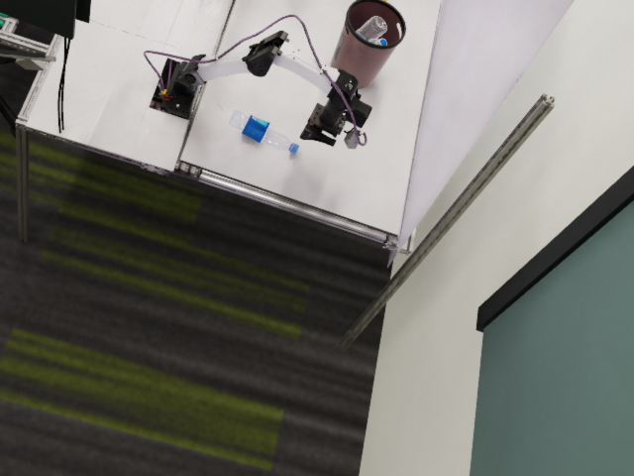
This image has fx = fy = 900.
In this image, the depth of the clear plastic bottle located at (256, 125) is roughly 2.77m.
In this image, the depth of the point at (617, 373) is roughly 1.64m.
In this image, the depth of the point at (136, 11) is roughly 2.91m.
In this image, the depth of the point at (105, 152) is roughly 2.67m.
